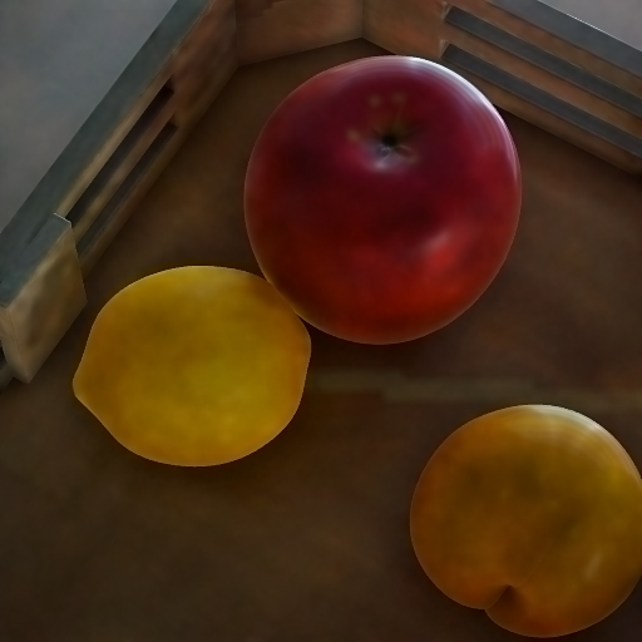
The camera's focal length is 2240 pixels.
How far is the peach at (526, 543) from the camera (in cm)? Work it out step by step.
True size ~ 6.0 cm
Edge pixels: (526, 405), (526, 635)
Size in the image = 635 - 405 = 230 px
Distance = focal length * true size / size in the image = 2240 * 6.0 / 230 = 58.4 cm
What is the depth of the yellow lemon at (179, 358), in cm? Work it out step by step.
True size ~ 5.9 cm
Edge pixels: (90, 329), (300, 399)
Size in the image = sqrt((300 - 90)**2 + (399 - 329)**2) = 221 px
Distance = focal length * true size / size in the image = 2240 * 5.9 / 221 = 59.8 cm
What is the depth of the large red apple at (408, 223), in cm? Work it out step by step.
True size ~ 7.5 cm
Edge pixels: (292, 91), (475, 300)
Size in the image = sqrt((475 - 292)**2 + (300 - 91)**2) = 278 px
Distance = focal length * true size / size in the image = 2240 * 7.5 / 278 = 60.4 cm
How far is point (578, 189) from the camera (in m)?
0.66
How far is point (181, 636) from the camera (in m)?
0.60
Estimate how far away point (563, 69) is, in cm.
64.6
